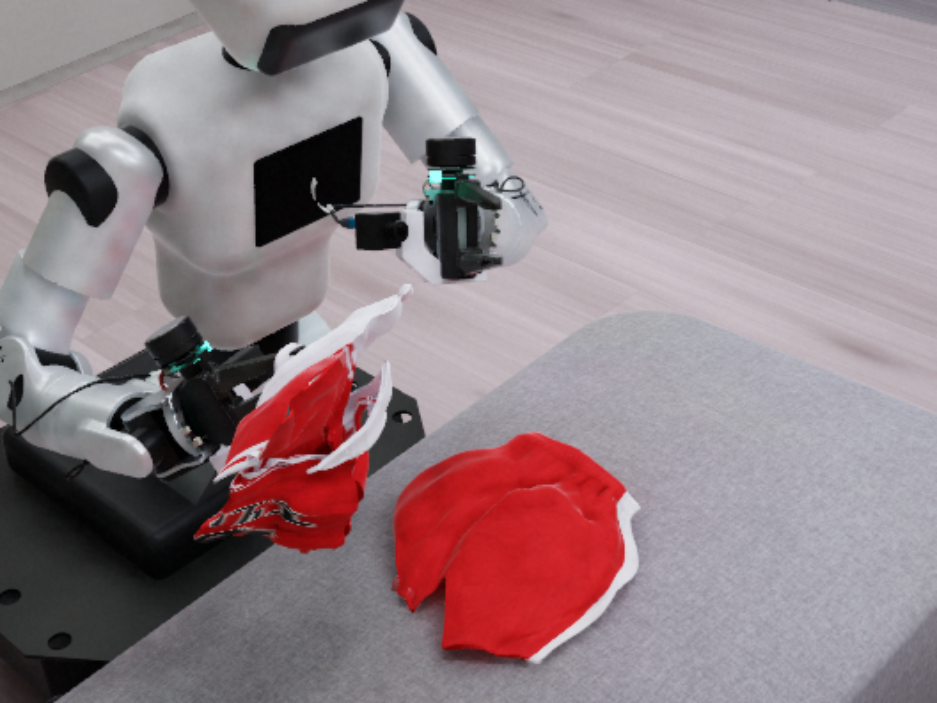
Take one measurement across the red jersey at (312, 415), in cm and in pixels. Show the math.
Physical size ≈ 9.8 cm
Edge pixels: (259, 398), (377, 438)
Apparent size = sqrt((377 - 259)^2 + (438 - 398)^2) = 125 px
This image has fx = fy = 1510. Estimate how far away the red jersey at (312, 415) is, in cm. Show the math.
Distance from the camera = focal length * physical size / apparent size = 1510 * 9.8 / 125 = 118.4 cm
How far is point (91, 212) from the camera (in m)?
1.330
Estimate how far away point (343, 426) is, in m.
1.233
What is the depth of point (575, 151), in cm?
297.4
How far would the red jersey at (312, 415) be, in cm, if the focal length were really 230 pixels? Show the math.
Distance from the camera = focal length * physical size / apparent size = 230 * 9.8 / 125 = 18.0 cm
